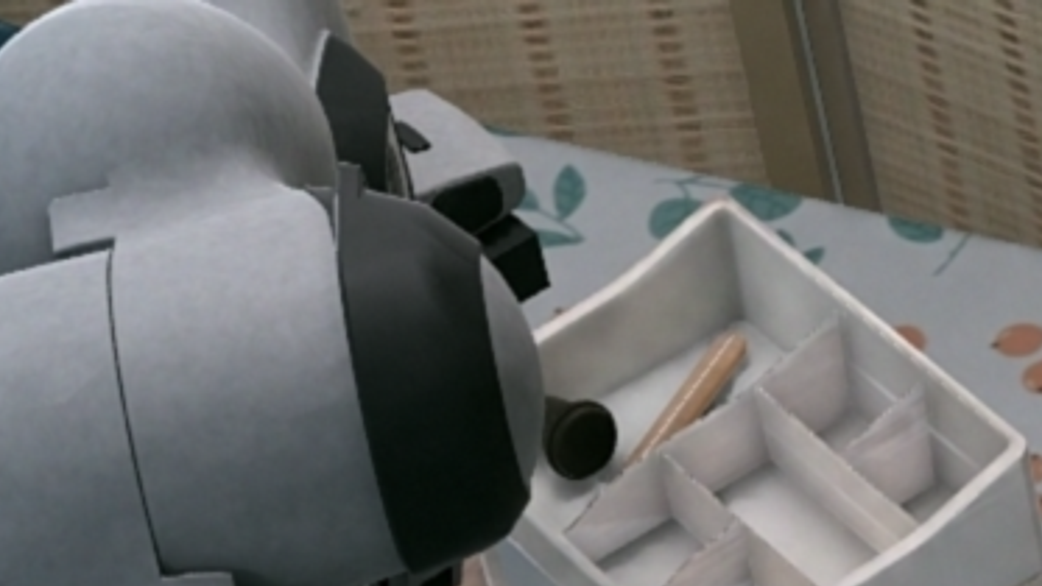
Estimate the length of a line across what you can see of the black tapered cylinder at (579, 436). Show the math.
Real span ≈ 3.1 cm
Opposite edges: (575, 479), (583, 399)
Span in pixels = sqrt((583 - 575)^2 + (479 - 399)^2) = 80 px
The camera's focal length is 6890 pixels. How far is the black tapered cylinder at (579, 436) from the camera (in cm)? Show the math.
Depth = focal length * real span / span in pixels = 6890 * 3.1 / 80 = 267.0 cm
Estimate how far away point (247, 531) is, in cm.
189.3
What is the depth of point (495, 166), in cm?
244.2
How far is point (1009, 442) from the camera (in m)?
2.515
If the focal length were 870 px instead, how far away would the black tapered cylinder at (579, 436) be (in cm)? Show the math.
Depth = focal length * real span / span in pixels = 870 * 3.1 / 80 = 33.7 cm
